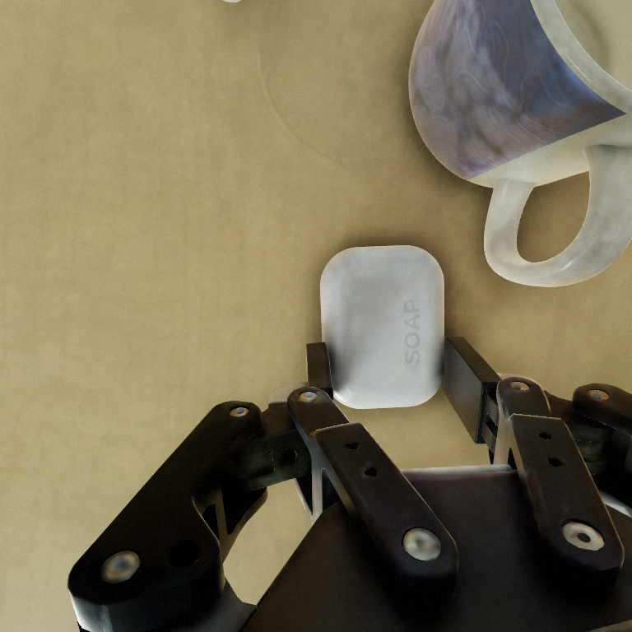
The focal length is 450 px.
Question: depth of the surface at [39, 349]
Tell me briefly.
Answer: The surface at [39, 349] is at a depth of 17.5 centimetres.

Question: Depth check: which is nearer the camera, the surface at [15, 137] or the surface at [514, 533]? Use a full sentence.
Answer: The surface at [15, 137] and the surface at [514, 533] differ in depth, and the closer of them is the surface at [514, 533].

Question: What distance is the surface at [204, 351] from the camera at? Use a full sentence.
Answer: The camera sees the surface at [204, 351] at a depth of 17.7 centimetres.

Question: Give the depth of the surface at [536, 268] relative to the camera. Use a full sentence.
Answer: The camera sees the surface at [536, 268] at a depth of 12.1 centimetres.

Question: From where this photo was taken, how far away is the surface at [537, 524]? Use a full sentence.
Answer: The surface at [537, 524] has a depth from the camera of 7.6 centimetres.

